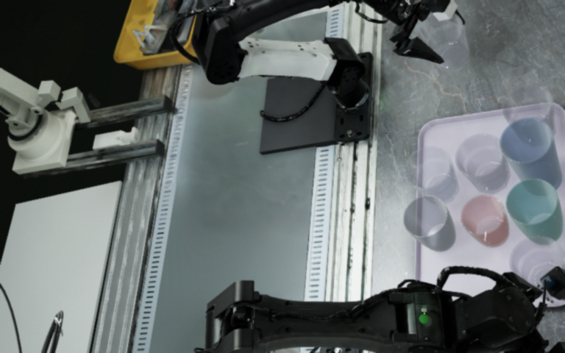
farthest of the spot at pixel 26,146 and the teal glass near 543,208 ... the spot at pixel 26,146
distance from camera to the spot at pixel 104,309 ... 1.75 m
range to the blue glass near 521,137 ... 1.39 m
